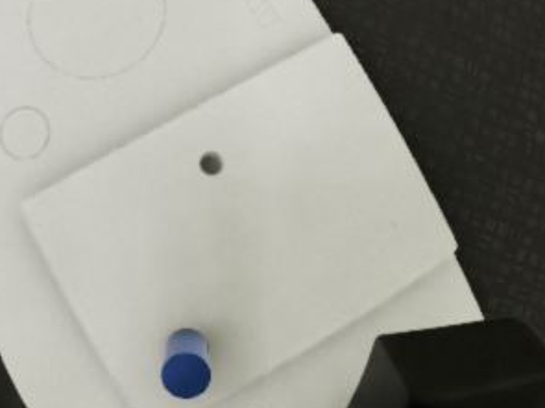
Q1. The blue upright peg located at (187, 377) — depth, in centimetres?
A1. Somewhere near 16.1 cm.

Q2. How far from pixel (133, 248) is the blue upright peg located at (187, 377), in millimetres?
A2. It's about 58 mm.

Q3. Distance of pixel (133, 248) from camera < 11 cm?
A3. No.

